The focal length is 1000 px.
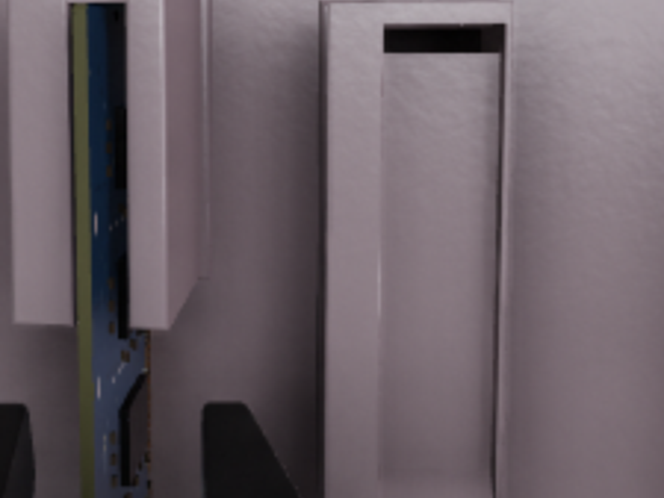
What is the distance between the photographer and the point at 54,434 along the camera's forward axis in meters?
0.12

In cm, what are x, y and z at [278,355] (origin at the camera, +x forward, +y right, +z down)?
(12.0, -0.6, 1.2)

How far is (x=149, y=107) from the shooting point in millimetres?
88

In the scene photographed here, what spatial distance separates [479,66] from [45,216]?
45 millimetres

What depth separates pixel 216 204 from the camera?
116 mm

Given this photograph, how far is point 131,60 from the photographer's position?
87 mm

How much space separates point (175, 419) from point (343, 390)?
27 millimetres

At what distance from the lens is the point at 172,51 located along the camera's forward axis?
9.1 cm

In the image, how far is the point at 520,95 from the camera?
4.50 inches

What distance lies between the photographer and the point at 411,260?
0.10 metres

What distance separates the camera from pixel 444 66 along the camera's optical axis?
0.10m

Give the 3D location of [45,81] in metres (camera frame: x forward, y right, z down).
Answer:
(0.088, -0.026, -0.015)

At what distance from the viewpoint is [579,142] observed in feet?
0.38

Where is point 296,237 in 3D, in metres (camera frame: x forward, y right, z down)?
(0.117, -0.004, -0.001)

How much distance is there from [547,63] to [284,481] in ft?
0.19
